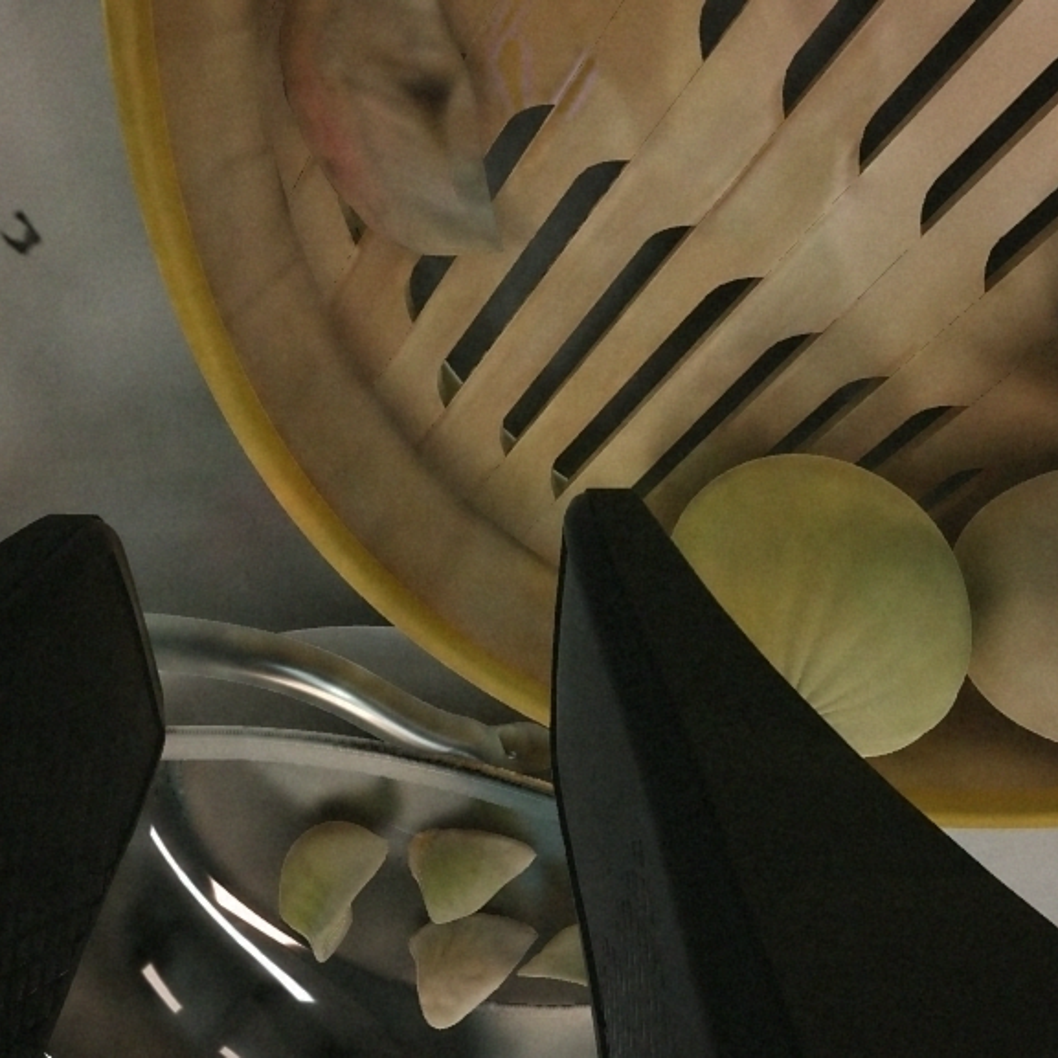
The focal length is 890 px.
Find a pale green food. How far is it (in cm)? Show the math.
Position in the image: (315, 867)
Edge pixels: (297, 931), (353, 822)
Apparent size = √((353 - 297)² + (931 - 822)²) = 123 px
Actual size ≈ 4.1 cm
Distance from the camera = focal length × actual size / apparent size = 890 × 4.1 / 123 = 29.7 cm
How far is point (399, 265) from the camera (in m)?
0.15
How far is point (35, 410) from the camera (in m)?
0.23
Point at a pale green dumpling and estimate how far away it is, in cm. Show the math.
Position in the image: (447, 864)
Edge pixels: (459, 828), (488, 899)
Apparent size = √((488 - 459)² + (899 - 828)²) = 77 px
Actual size ≈ 2.3 cm
Distance from the camera = focal length × actual size / apparent size = 890 × 2.3 / 77 = 26.6 cm
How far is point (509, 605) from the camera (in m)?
0.17
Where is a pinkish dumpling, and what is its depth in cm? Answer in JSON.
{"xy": [397, 122], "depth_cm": 13.0}
